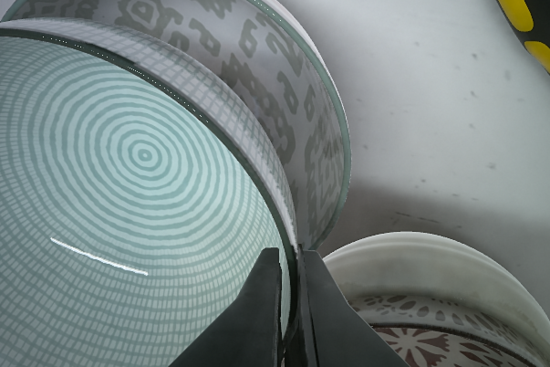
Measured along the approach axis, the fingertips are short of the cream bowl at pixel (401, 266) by 2 inches.
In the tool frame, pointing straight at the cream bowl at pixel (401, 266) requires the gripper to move down.
